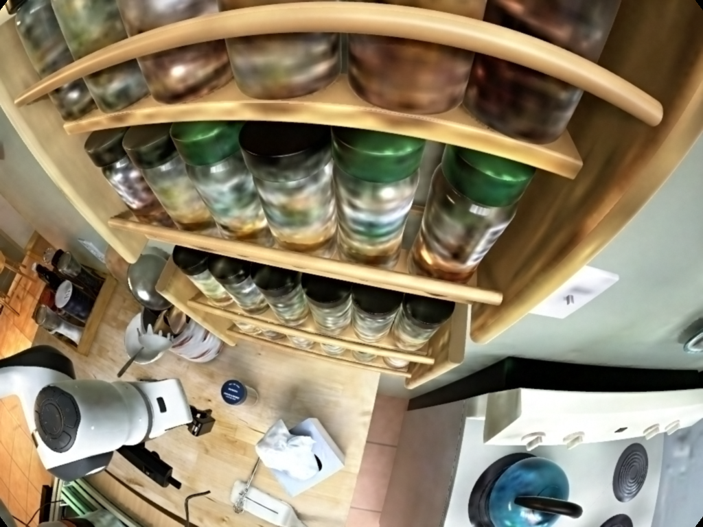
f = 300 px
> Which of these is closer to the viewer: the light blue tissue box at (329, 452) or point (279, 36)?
point (279, 36)
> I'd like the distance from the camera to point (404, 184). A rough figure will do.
13 cm
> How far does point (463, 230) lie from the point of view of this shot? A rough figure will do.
13 cm
